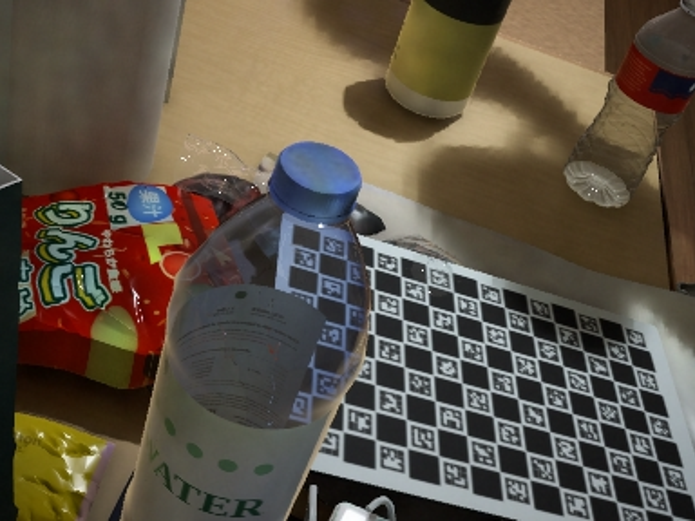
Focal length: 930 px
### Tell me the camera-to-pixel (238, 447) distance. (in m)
0.365 metres.

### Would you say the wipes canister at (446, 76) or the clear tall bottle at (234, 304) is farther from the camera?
The wipes canister.

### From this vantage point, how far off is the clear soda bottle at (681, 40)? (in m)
0.738 metres.

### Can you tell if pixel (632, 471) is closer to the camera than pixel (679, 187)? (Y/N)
Y.

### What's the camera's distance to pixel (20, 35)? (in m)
0.573 metres.

